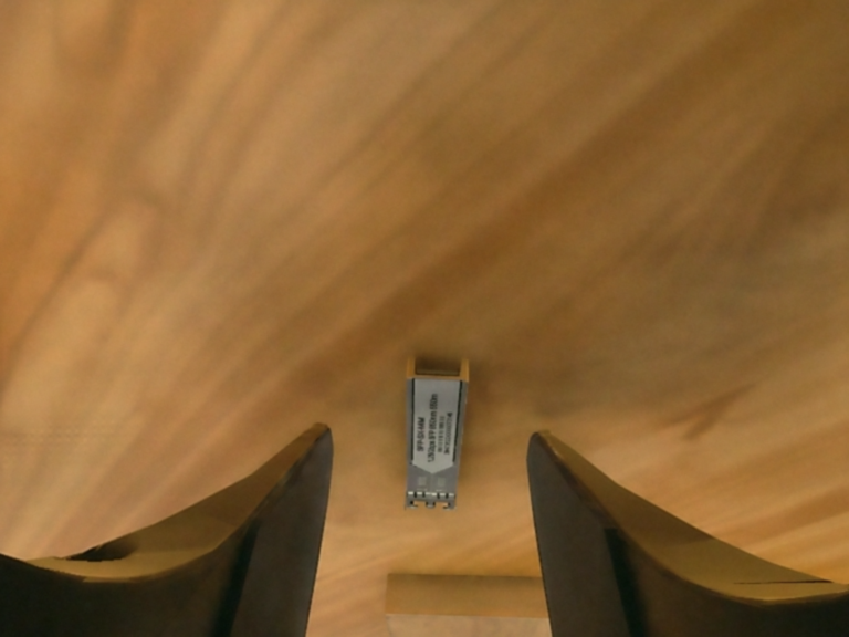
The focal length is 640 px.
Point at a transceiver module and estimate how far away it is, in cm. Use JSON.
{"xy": [444, 430], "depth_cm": 14.8}
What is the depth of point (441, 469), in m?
0.159
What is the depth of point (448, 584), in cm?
22.6
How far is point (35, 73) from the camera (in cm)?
9.7
